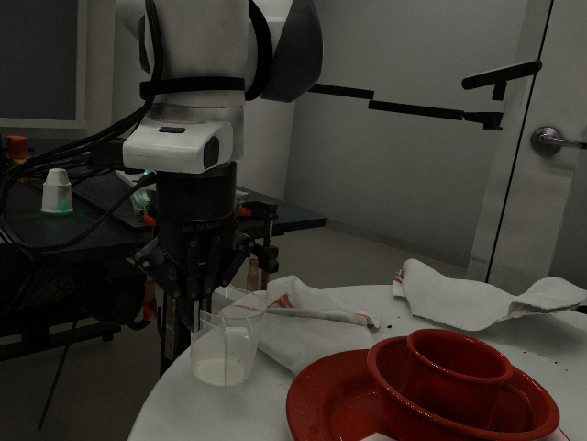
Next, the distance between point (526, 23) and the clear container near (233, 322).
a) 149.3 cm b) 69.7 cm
a
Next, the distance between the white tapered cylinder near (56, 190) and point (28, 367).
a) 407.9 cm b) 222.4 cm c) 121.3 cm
c
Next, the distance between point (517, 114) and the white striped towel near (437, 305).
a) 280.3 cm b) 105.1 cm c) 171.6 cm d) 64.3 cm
b
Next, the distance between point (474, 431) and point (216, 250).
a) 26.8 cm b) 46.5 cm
a
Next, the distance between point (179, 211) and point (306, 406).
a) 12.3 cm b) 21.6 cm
b
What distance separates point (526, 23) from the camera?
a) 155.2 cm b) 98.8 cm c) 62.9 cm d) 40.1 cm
a
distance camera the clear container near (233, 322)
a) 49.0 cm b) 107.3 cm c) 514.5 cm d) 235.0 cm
a
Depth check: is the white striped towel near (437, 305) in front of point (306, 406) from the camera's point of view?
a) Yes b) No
b
